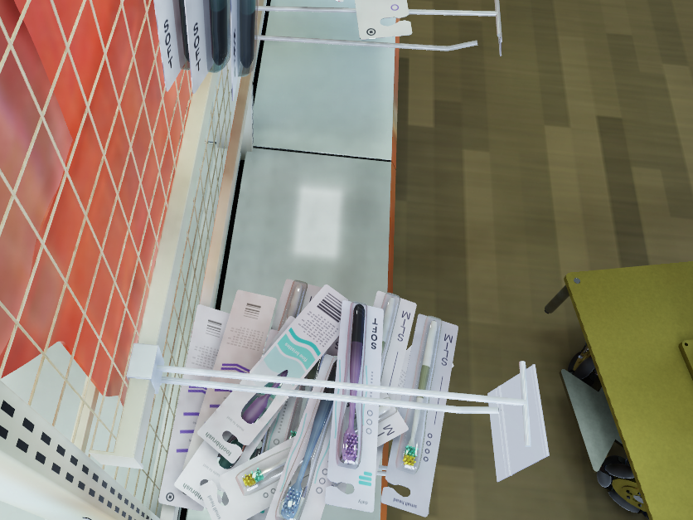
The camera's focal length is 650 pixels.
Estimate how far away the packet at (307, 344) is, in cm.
75.1
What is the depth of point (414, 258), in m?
1.582
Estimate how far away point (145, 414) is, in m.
0.456
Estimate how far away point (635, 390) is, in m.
1.152
